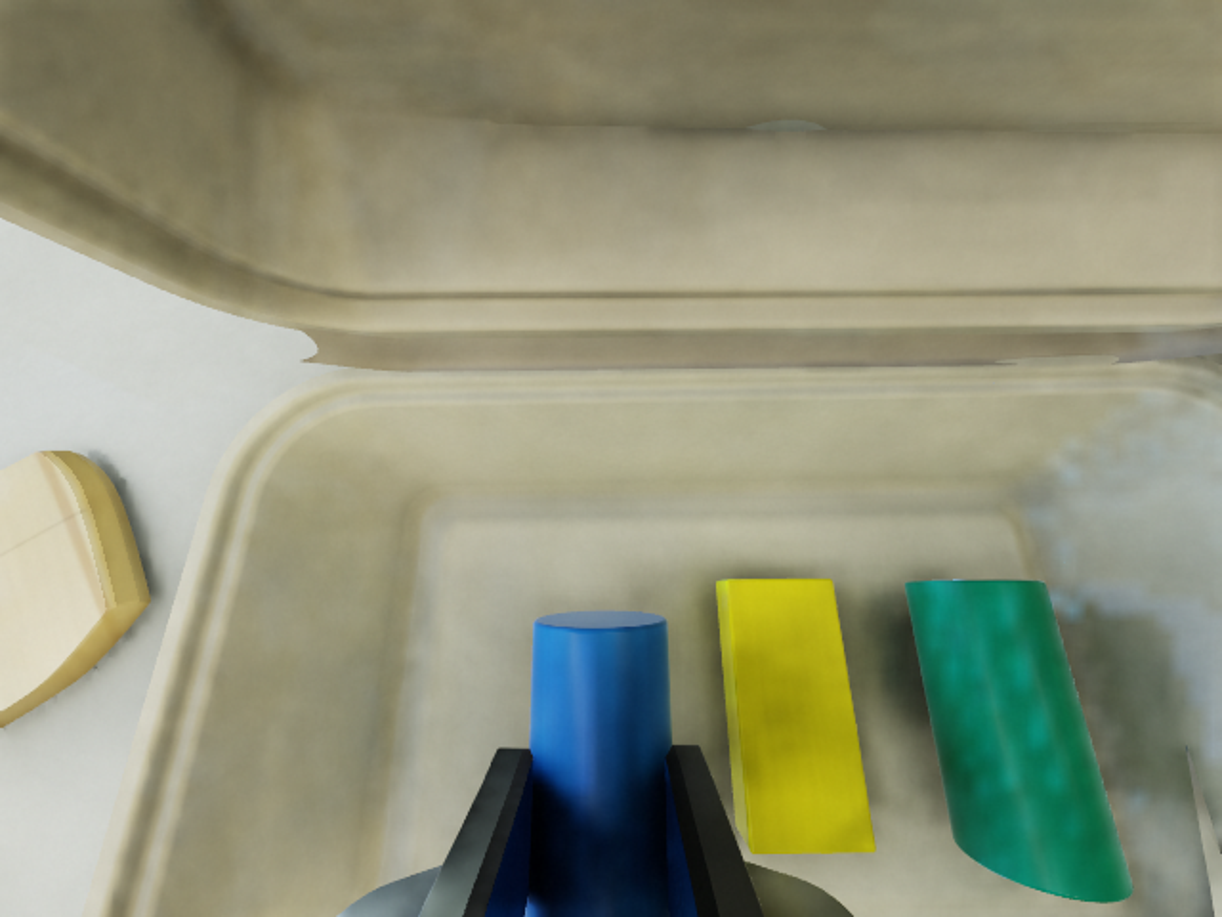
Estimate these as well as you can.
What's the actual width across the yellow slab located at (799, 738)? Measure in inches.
1.1 inches

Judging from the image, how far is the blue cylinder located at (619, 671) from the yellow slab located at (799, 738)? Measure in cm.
5.6 centimeters

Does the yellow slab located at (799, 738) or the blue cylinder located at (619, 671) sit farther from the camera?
The yellow slab

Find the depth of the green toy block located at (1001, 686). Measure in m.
0.090 meters

